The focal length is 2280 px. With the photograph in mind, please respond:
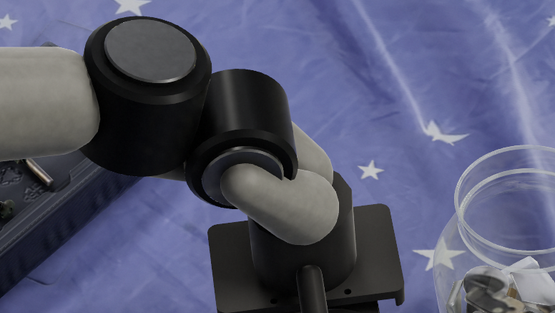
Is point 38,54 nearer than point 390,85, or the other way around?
point 38,54

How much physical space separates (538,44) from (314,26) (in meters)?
0.151

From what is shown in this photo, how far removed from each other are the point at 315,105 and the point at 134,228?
0.504 feet

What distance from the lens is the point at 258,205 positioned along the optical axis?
1150mm

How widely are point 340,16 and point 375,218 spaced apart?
30.4 centimetres

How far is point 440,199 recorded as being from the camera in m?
1.426

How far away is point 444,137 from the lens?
57.46 inches

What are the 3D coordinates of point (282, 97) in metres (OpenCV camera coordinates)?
(0.003, -0.030, 1.175)

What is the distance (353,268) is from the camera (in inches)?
48.69

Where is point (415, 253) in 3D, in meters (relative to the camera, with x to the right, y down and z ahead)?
(0.084, 0.060, 1.399)

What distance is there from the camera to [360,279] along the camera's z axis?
1231mm

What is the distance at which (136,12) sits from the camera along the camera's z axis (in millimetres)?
1570

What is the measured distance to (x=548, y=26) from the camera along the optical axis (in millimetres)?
1534

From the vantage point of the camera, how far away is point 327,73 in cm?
151.5

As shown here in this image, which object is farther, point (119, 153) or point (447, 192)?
point (447, 192)
